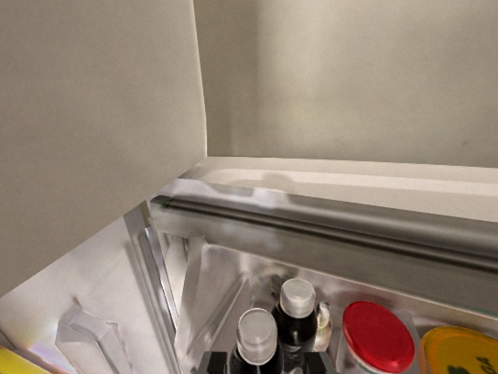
(1) What's the along-axis gap between the gripper tips and pixel (285, 159)?
a) 7.6 centimeters b) 2.9 centimeters c) 4.7 centimeters
Solution: a
(2) For pixel (308, 345), what's the left/right correction for the gripper?
a) right 4.3 centimeters b) left 4.3 centimeters
Solution: a
(3) What lateral offset do the fingertips have to make up to be aligned with pixel (285, 159)?
a) left 2.6 centimeters b) right 2.6 centimeters
Solution: b
(4) whats the distance to pixel (257, 301) from the gripper fingers
a) 15.2 centimeters b) 6.5 centimeters c) 9.9 centimeters
Solution: a
(5) How far does the TCP still need to travel forward to reach the level of pixel (308, 345)?
a) 11.4 centimeters b) 1.1 centimeters c) 5.2 centimeters d) 2.4 centimeters
Solution: c
